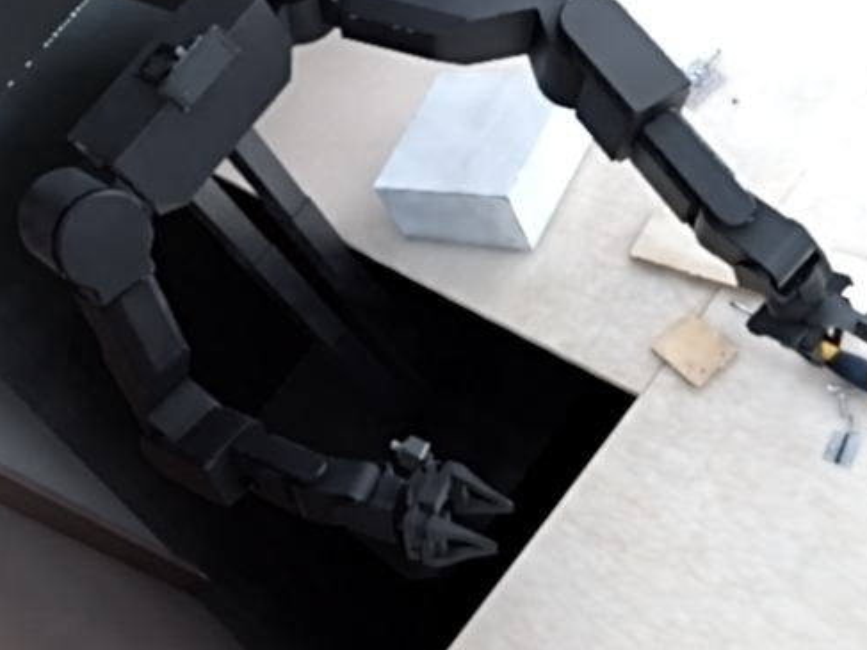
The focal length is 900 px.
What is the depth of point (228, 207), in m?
1.294
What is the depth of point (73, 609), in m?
1.407
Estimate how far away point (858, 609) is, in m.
0.918
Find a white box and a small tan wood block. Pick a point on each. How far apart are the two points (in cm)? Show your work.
White box: at (518, 154), depth ≈ 125.0 cm
Small tan wood block: at (689, 335), depth ≈ 113.7 cm
Offset across the image ≈ 31.6 cm
Depth offset = 125.0 − 113.7 = 11.3 cm
Distance = √(offset across the image² + depth offset²) = √(31.6² + 11.3²) = 33.6 cm
